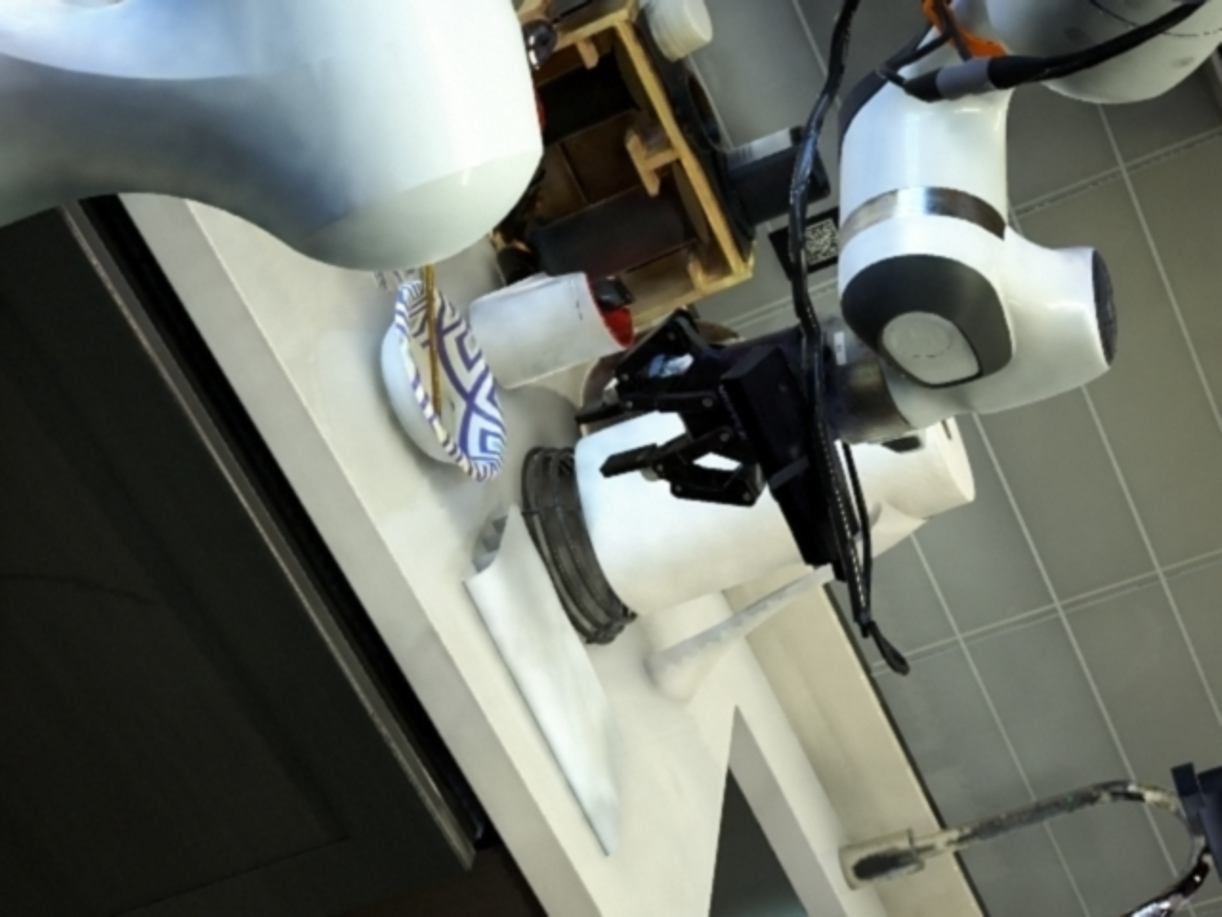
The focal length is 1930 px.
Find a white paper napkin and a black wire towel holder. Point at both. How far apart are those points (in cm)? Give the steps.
White paper napkin: at (562, 703), depth: about 140.4 cm
Black wire towel holder: at (562, 453), depth: about 156.0 cm
Offset across the image: about 18.2 cm
Depth offset = 156.0 - 140.4 = 15.6 cm
Straight-line distance = sqrt(offset across the image^2 + depth offset^2) = sqrt(18.2^2 + 15.6^2) = 24.0 cm
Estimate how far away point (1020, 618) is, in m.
1.940
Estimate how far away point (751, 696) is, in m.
1.918
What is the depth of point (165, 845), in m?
1.352
